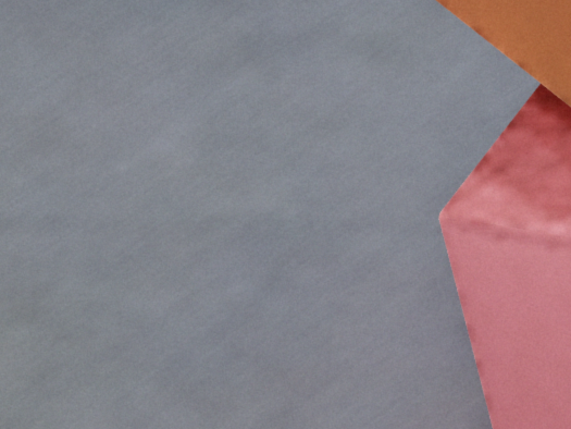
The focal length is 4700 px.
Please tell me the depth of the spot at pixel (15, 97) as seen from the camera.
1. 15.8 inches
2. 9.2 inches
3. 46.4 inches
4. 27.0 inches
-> 4. 27.0 inches
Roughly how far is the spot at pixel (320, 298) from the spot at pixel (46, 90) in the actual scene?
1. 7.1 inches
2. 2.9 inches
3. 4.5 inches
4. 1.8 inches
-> 2. 2.9 inches
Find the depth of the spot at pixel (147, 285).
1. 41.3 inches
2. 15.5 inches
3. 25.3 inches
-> 3. 25.3 inches
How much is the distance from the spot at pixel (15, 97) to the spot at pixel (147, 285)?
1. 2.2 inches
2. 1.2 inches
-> 1. 2.2 inches
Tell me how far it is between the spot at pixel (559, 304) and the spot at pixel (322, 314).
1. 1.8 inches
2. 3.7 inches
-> 2. 3.7 inches
